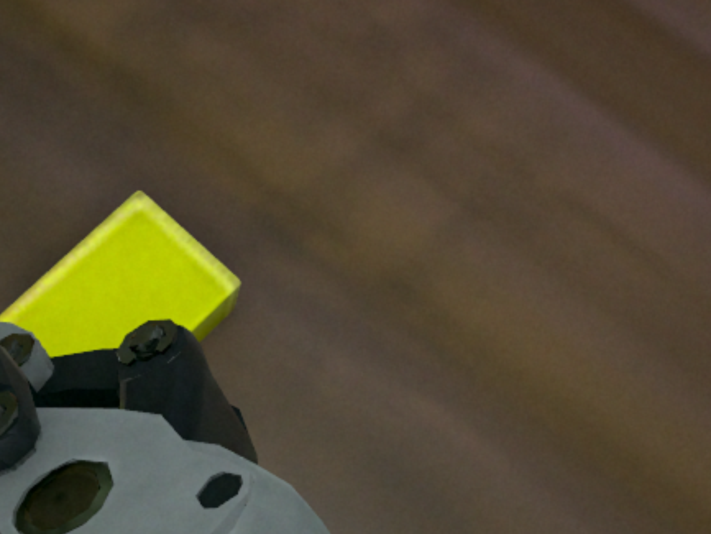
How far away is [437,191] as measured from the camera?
1.285ft

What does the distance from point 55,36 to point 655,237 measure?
0.438ft

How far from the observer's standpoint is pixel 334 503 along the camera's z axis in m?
0.362

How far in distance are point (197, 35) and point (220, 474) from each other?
0.205 metres

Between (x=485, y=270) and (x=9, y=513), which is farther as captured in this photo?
(x=485, y=270)

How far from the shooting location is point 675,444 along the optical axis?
37.8cm

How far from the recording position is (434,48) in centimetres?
40.5

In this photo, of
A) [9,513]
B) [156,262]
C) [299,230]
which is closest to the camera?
[9,513]

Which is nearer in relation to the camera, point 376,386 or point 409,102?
point 376,386

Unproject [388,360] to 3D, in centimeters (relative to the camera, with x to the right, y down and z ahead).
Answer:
(0.7, 1.9, 37.5)

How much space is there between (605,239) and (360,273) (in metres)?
0.053

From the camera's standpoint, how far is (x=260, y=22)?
40.1 centimetres

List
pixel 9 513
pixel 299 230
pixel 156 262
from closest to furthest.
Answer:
pixel 9 513 → pixel 156 262 → pixel 299 230

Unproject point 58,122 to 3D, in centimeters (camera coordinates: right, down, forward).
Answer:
(-6.1, -3.0, 38.4)

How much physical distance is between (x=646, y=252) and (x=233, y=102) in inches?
3.63

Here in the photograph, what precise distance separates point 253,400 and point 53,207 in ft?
0.187

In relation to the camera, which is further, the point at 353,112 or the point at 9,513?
the point at 353,112

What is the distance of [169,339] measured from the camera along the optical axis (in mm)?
244

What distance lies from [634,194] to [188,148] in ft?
0.313

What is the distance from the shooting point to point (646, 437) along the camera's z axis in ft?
1.238

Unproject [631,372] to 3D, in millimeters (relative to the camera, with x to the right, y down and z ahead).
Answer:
(56, 22, 383)

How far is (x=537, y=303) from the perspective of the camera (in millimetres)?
385

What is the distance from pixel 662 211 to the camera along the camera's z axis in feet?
1.306
